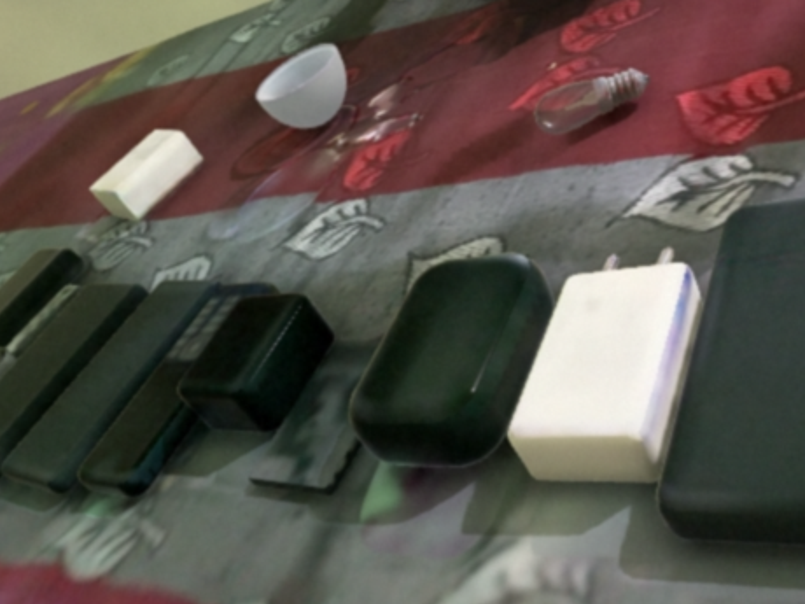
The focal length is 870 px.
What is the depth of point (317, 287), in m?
0.43
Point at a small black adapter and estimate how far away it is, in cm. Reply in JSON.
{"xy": [284, 356], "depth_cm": 36.0}
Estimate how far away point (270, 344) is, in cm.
35.7
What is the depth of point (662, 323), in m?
0.27
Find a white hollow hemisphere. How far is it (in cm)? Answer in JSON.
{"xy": [300, 91], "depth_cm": 52.7}
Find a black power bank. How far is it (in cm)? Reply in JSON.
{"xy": [760, 436], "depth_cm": 22.9}
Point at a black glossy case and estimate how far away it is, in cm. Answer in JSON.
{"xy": [413, 384], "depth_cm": 29.1}
